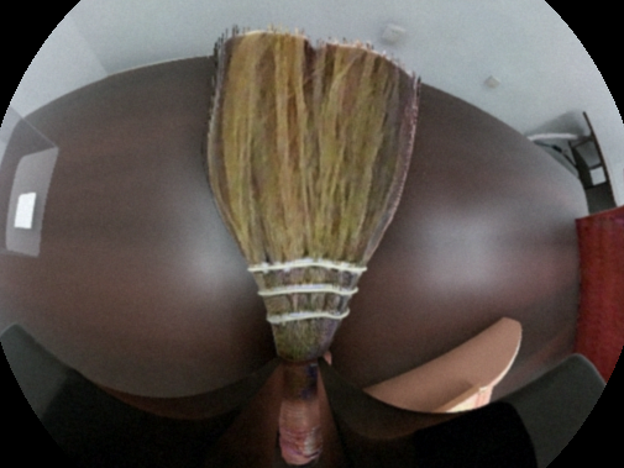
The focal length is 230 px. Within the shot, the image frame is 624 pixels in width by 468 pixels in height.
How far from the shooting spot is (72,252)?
105 mm

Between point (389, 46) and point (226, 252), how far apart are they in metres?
1.246

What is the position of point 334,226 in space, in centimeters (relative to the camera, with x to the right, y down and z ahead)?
(1.1, -0.4, 10.9)

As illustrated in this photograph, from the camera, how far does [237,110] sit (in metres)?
0.107

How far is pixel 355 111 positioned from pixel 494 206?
0.173m

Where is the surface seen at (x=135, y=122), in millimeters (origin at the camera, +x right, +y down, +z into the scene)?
(-141, -88, 127)

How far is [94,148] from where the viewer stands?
11.8 cm

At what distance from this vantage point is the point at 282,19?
69.5 centimetres

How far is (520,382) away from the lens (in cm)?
15.7

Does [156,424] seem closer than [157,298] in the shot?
Yes

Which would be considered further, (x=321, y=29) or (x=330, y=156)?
(x=321, y=29)

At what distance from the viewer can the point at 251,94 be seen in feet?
0.351

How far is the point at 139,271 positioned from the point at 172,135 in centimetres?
9.7

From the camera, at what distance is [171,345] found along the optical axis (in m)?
0.113

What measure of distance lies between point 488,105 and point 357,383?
1.772 metres

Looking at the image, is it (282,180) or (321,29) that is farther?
(321,29)

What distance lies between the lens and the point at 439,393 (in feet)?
0.315
